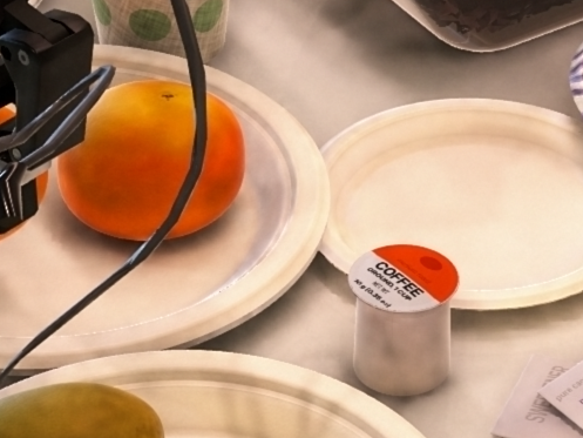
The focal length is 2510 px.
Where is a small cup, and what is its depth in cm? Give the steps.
Pixel: (418, 311)
Opposite edges: (404, 244), (404, 395)
Apparent size = 395 − 244 = 151 px
Real size ≈ 5.9 cm
Distance = focal length × real size ÷ apparent size = 2510 × 5.9 ÷ 151 = 98.1 cm
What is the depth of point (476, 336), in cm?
101.5
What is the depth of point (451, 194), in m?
1.089
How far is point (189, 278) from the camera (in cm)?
102.7
